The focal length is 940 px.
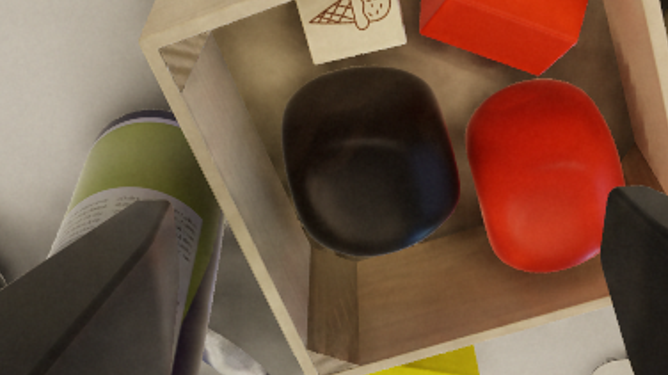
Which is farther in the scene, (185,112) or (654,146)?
(654,146)

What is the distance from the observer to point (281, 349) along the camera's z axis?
38.1 cm

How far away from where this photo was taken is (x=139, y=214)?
101 mm

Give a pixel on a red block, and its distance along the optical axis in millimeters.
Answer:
[512, 27], 269 millimeters

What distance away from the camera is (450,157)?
287 millimetres

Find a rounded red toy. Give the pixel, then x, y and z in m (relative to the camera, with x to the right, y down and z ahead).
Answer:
[544,205], at (0.063, 0.005, 0.283)

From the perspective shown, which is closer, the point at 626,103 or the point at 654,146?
the point at 654,146

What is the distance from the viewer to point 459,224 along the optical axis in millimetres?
345

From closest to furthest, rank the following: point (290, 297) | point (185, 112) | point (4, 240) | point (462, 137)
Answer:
point (185, 112), point (290, 297), point (462, 137), point (4, 240)

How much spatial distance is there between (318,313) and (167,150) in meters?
0.07

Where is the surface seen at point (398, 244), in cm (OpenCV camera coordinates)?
(2.0, 1.8, 29.0)

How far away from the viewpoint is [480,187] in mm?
293

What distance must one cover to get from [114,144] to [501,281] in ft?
0.44

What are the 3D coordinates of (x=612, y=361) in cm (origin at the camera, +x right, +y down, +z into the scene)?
(11.3, 7.1, 38.0)

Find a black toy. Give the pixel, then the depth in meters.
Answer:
(386, 143), 0.273 meters

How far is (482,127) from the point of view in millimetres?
299

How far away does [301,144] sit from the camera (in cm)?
27.7

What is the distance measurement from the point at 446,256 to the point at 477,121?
5.7 centimetres

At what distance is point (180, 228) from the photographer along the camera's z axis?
0.27 m

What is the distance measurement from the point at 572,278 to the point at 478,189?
43 mm
